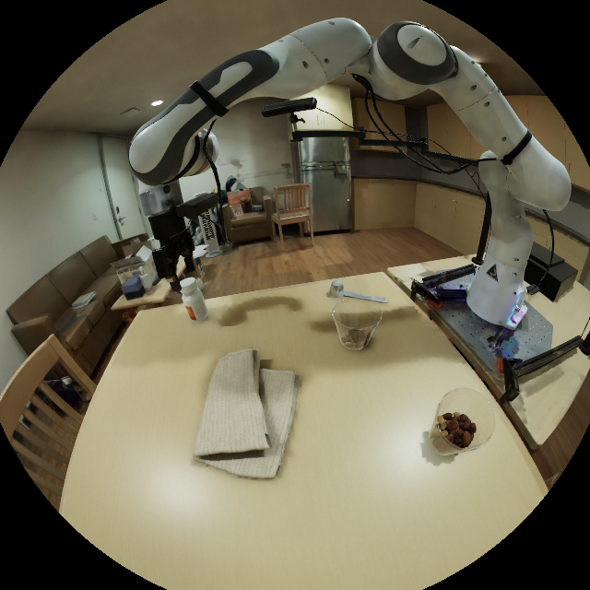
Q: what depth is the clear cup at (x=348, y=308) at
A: about 40.9 centimetres
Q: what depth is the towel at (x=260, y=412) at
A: about 26.3 centimetres
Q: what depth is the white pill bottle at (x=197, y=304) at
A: about 47.4 centimetres
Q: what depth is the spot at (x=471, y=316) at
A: about 43.8 centimetres
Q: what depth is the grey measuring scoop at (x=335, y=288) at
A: about 51.8 centimetres
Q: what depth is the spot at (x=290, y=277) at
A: about 228.7 centimetres
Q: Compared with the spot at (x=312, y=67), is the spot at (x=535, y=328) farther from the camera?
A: yes
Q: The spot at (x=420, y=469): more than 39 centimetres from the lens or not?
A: no
